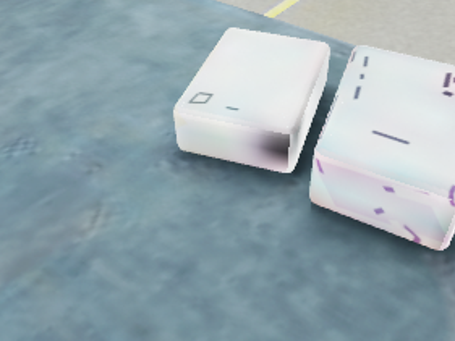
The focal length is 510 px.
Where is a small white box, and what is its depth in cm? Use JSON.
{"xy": [253, 118], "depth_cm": 19.8}
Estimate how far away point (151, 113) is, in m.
0.241
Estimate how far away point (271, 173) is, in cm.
21.0
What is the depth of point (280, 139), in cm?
19.5
